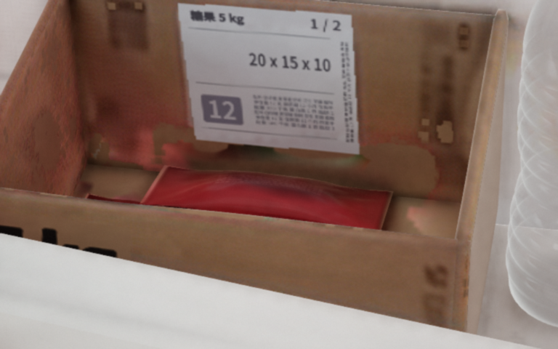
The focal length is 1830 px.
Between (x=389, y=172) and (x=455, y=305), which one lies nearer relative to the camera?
(x=455, y=305)

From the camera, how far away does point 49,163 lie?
0.82 metres

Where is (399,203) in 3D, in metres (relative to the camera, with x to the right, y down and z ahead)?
(0.056, 0.014, 0.852)

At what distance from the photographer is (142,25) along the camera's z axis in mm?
824

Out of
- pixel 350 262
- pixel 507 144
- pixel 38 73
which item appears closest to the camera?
pixel 350 262

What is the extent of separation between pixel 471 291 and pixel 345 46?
0.488 ft

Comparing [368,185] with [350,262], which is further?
[368,185]

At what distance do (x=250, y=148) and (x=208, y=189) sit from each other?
3.5 cm

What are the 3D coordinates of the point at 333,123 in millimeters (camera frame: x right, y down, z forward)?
(25, -23, 837)

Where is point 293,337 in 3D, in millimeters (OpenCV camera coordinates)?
(5, 56, 633)

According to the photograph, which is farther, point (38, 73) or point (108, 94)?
point (108, 94)

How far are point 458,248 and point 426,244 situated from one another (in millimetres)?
12

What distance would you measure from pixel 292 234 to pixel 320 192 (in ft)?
0.48

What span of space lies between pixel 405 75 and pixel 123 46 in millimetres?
129

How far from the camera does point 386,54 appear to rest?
0.81 meters

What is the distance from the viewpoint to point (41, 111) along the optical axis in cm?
80.0

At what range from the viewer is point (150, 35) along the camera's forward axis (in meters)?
0.83

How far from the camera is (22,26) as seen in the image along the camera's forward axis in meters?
0.85

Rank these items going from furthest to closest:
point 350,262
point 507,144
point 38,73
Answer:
point 507,144, point 38,73, point 350,262

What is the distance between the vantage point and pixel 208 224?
69.5 cm

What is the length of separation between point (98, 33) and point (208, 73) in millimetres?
53

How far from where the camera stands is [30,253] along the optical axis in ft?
2.17

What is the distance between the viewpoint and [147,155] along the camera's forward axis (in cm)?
86.9
